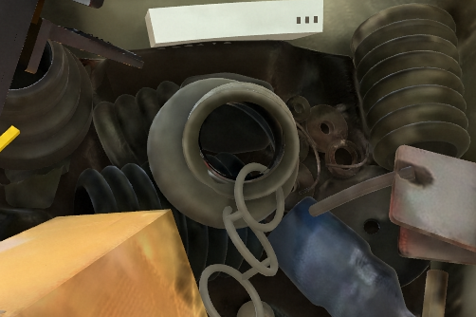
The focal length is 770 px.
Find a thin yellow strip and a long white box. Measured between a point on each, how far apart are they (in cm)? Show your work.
Thin yellow strip: pixel (8, 135), depth ≈ 55.0 cm
Long white box: pixel (182, 22), depth ≈ 62.9 cm
Offset across the image ≈ 14.9 cm
Depth offset = 62.9 - 55.0 = 7.9 cm
Distance = sqrt(offset across the image^2 + depth offset^2) = sqrt(14.9^2 + 7.9^2) = 16.9 cm
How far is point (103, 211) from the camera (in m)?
0.560
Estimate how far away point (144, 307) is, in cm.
48.5
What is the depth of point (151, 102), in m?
0.648
